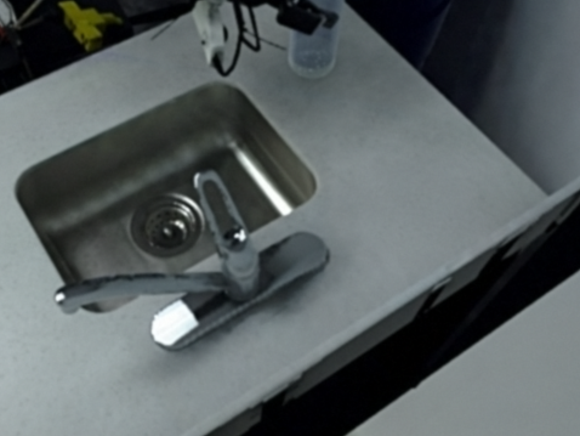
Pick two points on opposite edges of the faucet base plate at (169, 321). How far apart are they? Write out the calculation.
Physical size ≈ 25.5 cm
Edges: (153, 339), (321, 240)
Size in pixels = √((321 − 153)² + (339 − 240)²) = 195 px
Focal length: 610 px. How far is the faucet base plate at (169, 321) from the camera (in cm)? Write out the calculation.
Depth = focal length × physical size / size in pixels = 610 × 25.5 / 195 = 79.8 cm
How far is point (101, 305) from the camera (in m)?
0.94
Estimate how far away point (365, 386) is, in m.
1.61
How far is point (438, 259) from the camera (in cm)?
81.6
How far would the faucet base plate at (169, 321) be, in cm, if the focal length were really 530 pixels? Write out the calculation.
Depth = focal length × physical size / size in pixels = 530 × 25.5 / 195 = 69.3 cm
